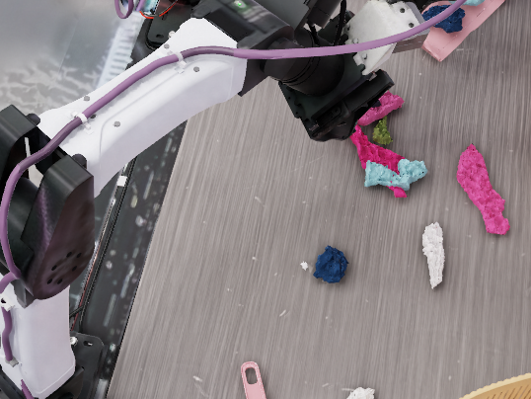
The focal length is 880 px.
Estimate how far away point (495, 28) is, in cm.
118.2
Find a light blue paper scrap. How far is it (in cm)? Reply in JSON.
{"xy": [417, 168], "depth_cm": 107.2}
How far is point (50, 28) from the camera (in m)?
1.254
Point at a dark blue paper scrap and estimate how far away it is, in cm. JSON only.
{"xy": [338, 264], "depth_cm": 102.9}
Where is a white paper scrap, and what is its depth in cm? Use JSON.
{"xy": [437, 260], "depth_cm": 102.1}
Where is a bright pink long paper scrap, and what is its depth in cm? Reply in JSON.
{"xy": [477, 177], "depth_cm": 106.8}
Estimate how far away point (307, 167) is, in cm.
111.4
